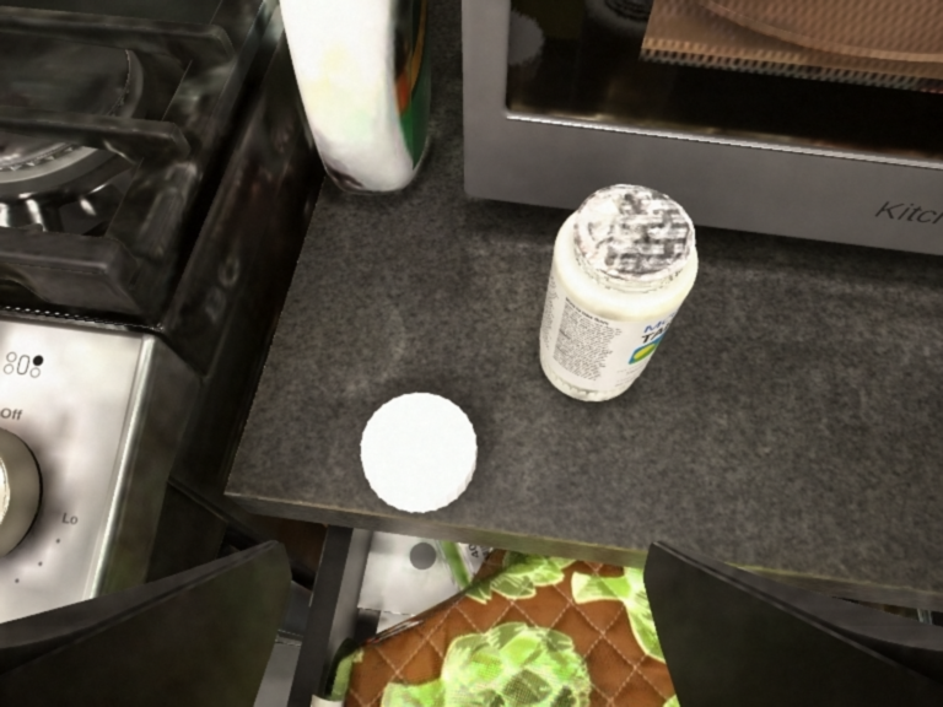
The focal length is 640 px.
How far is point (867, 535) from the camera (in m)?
0.277
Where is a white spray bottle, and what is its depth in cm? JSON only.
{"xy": [353, 111], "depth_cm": 29.5}
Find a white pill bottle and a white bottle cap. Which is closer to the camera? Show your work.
White pill bottle: at (620, 268), depth ≈ 21.8 cm
White bottle cap: at (419, 459), depth ≈ 27.5 cm
Comparison: 21.8 < 27.5
Answer: white pill bottle
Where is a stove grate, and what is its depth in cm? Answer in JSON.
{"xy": [74, 269], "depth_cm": 22.1}
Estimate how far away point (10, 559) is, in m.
0.220
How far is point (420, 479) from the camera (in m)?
0.271
